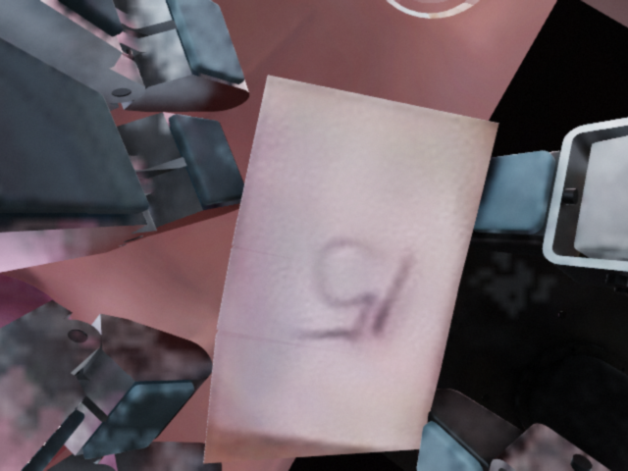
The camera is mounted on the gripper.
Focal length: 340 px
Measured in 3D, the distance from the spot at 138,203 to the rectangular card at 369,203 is 54 mm.
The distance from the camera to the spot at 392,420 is 100 mm.
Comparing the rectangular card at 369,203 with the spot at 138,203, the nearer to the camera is the spot at 138,203.
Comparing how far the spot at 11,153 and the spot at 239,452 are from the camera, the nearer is the spot at 11,153.
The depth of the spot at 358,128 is 86 mm.
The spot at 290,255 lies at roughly 91 mm from the camera.
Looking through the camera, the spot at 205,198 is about 81 mm away.
